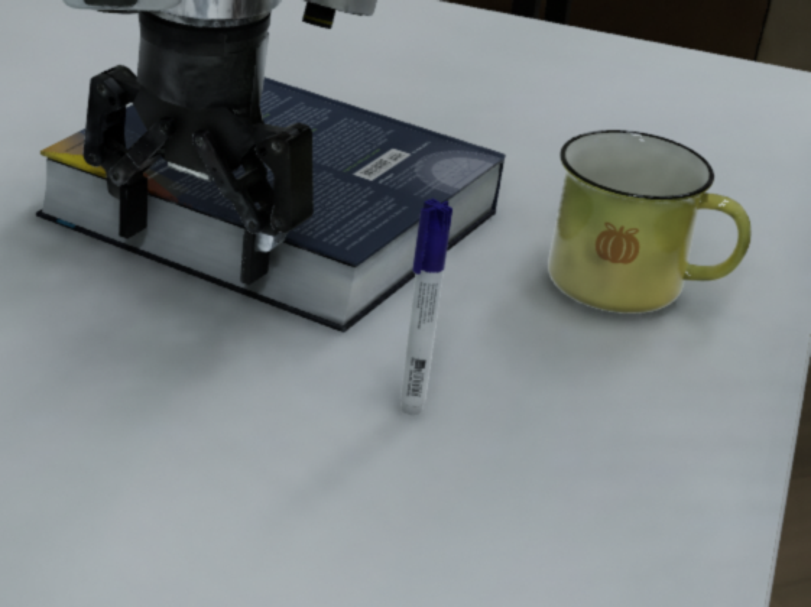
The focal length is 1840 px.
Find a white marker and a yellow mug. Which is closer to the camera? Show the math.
White marker: at (422, 291), depth ~ 100.3 cm
Yellow mug: at (645, 233), depth ~ 113.3 cm
Depths: 100.3 < 113.3
Answer: white marker
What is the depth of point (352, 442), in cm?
102.2
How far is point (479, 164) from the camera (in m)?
1.228
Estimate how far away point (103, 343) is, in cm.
108.5
